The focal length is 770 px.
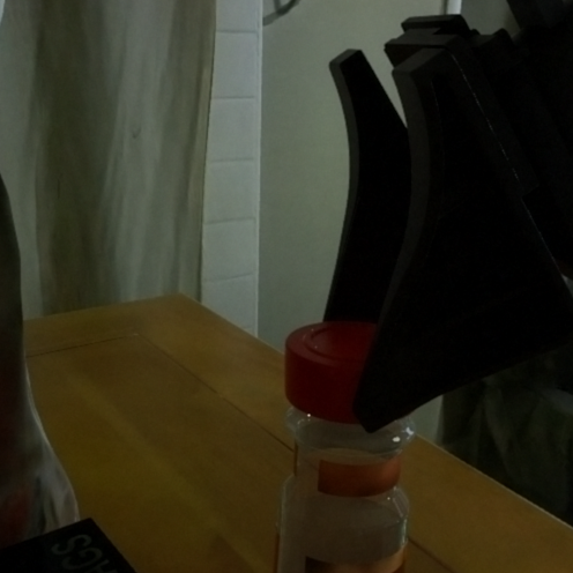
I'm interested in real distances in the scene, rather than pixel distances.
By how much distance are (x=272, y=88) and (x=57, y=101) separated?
0.45 metres

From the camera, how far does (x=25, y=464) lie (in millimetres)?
293

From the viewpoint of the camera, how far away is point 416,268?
237 millimetres

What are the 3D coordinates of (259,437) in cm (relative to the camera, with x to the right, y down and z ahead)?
(-1.7, 9.6, 49.2)

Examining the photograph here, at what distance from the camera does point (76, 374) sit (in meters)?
0.57

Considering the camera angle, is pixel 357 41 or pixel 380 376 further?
pixel 357 41

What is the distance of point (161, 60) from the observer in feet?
3.95

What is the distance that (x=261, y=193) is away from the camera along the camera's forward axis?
4.918 ft

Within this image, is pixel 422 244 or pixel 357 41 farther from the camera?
pixel 357 41

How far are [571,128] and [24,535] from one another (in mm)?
247

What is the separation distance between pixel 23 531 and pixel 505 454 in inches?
74.84

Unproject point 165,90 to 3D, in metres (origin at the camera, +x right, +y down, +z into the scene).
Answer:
(-0.189, -0.306, 1.223)

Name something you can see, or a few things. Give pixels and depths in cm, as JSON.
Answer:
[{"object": "bottle", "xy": [336, 464], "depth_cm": 27.6}]

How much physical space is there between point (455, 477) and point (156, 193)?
906 millimetres

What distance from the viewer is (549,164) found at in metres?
0.24

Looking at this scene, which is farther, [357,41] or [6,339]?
[357,41]

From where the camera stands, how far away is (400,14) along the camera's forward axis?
5.156ft

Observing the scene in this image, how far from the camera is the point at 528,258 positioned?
0.794 ft
